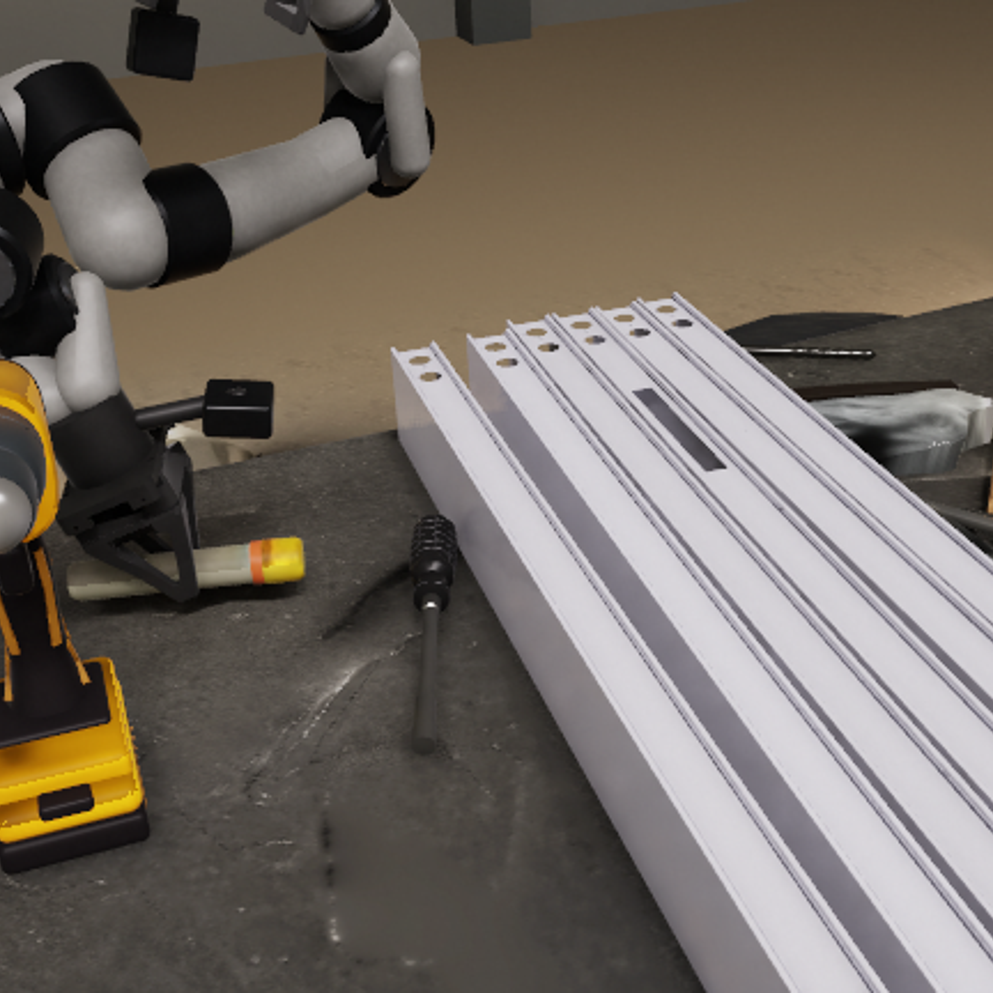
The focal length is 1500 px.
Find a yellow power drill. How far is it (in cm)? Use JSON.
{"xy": [67, 805], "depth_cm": 76.9}
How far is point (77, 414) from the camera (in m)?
0.89
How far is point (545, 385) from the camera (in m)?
1.10
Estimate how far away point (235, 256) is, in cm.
119.8
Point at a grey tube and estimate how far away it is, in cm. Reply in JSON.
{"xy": [244, 568], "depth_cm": 96.8}
